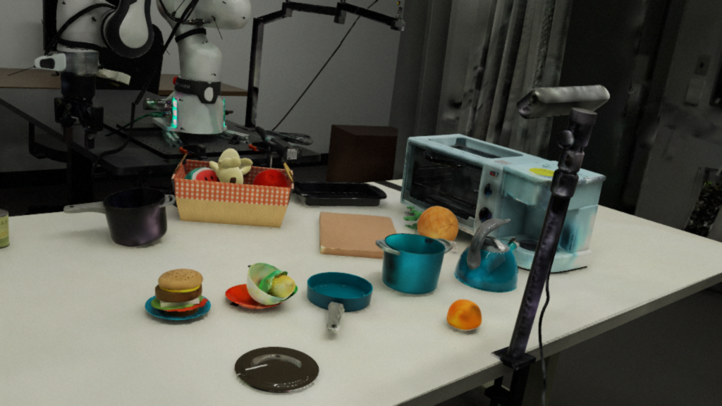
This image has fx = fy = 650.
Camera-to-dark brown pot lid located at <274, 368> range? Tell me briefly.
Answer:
Approximately 0.87 m.
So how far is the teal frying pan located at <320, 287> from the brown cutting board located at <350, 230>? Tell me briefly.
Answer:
About 0.31 m.
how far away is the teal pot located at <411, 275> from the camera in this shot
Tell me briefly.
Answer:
About 1.17 m from the camera.
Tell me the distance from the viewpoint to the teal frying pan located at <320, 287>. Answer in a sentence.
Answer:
It's about 1.16 m away.
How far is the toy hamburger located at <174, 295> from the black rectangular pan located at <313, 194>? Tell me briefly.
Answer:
roughly 0.82 m
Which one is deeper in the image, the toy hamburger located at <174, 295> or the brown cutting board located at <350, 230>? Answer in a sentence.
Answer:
I'd go with the brown cutting board.
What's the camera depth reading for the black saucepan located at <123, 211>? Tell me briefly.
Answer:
Roughly 1.21 m from the viewpoint.
